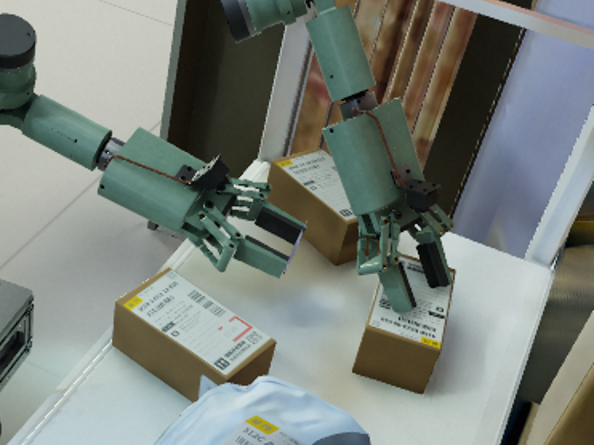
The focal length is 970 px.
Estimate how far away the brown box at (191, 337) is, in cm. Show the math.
Actual size ≈ 9.7 cm
Edge pixels: (162, 380), (217, 301)
Size in the image = √((217 - 162)² + (380 - 301)²) = 96 px
Depth = focal length × actual size / size in the image = 970 × 9.7 / 96 = 98.0 cm
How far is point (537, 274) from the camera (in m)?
1.199
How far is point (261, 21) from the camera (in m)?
0.951
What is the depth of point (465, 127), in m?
2.025
